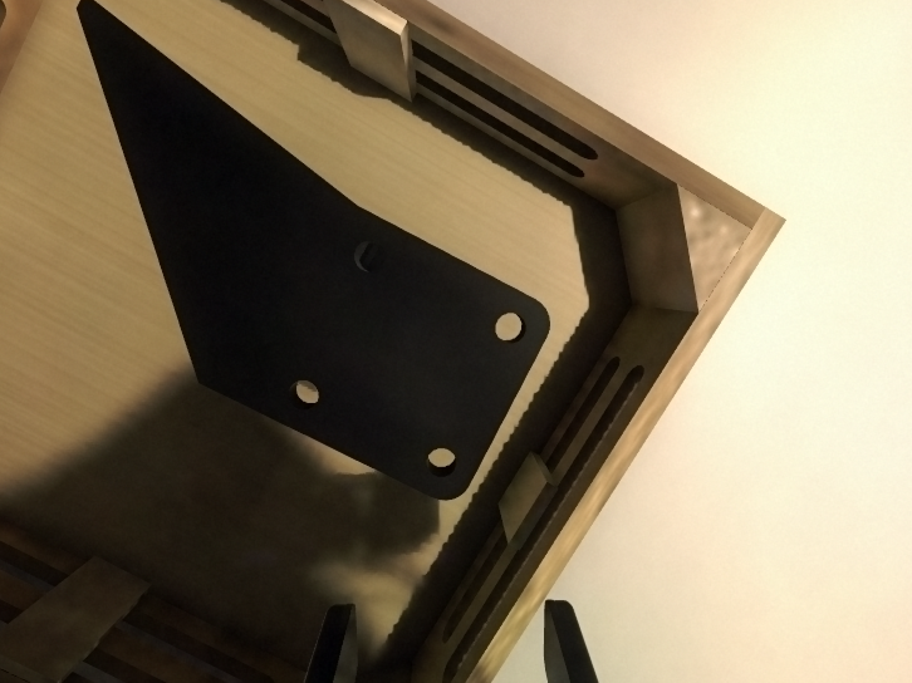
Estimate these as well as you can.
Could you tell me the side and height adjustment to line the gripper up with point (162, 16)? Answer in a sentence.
Move 12.1 cm left and 19.1 cm up.
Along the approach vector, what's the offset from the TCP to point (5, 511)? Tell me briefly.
8.4 cm ahead.
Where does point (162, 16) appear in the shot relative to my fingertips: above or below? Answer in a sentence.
In the shot, point (162, 16) is above the fingertips.
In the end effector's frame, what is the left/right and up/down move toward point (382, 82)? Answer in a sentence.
Shift it 2.8 cm left and 16.4 cm up.
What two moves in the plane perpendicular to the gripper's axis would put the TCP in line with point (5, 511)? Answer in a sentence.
It's 20.7 cm left and 2.6 cm down.
